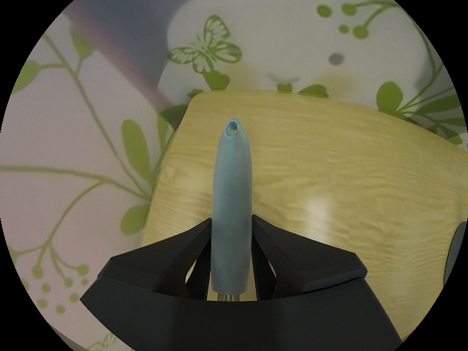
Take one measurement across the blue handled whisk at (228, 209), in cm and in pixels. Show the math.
Physical size ≈ 2.5 cm
Edge pixels: (211, 209), (252, 210)
Size in pixels = √((252 − 211)² + (210 − 209)²) = 41 px
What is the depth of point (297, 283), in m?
0.029
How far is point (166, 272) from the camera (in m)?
0.033
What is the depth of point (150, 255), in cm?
4.0
